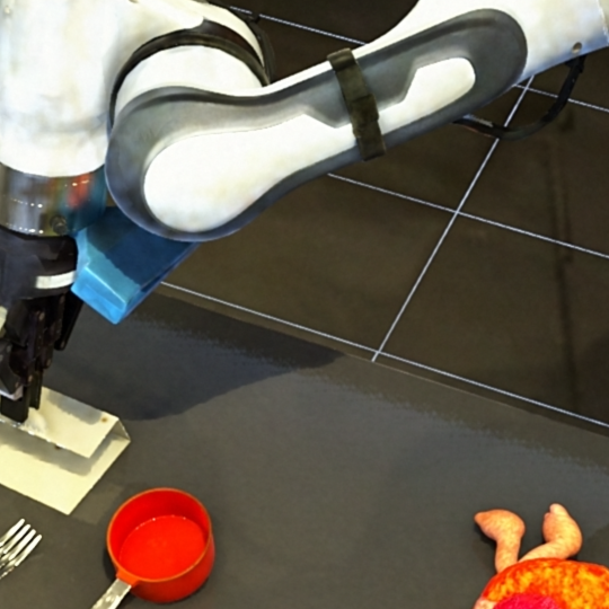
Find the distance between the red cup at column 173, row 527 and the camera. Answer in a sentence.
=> From the viewpoint of this photo, the red cup at column 173, row 527 is 1.45m away.
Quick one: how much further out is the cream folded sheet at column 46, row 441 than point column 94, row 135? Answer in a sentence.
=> Behind point column 94, row 135, at a greater camera distance, sits the cream folded sheet at column 46, row 441, by 0.20m.
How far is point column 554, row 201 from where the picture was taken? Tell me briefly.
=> The camera is separated from point column 554, row 201 by 3.05m.
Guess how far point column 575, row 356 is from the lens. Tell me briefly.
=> Measured from the camera, point column 575, row 356 is 2.83m away.
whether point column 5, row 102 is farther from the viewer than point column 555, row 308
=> No.
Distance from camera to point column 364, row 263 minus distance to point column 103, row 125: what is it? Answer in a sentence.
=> Taking point column 103, row 125 as the reference, point column 364, row 263 is farther away by 1.64m.
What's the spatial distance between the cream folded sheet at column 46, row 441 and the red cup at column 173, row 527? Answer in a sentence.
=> The vector from the cream folded sheet at column 46, row 441 to the red cup at column 173, row 527 has a length of 0.13m.
